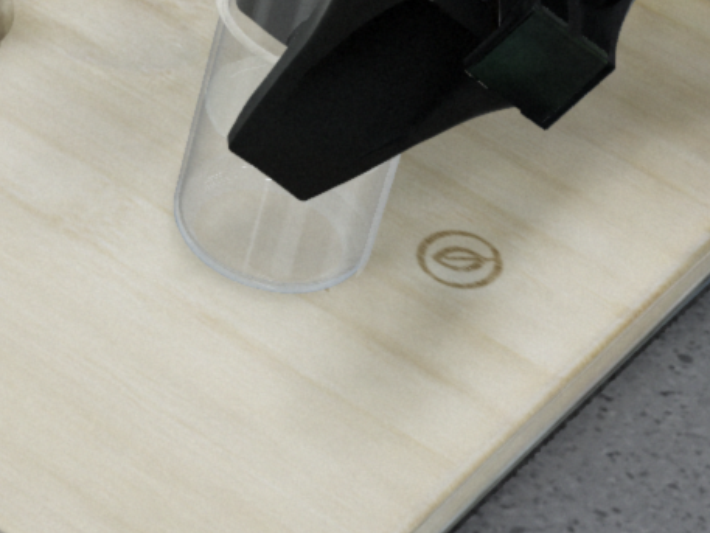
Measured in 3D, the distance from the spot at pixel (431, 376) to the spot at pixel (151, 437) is 0.065 m.
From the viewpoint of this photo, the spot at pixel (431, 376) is 0.633 m away.
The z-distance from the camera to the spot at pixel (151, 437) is 0.602 m.
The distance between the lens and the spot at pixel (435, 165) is 0.690 m.
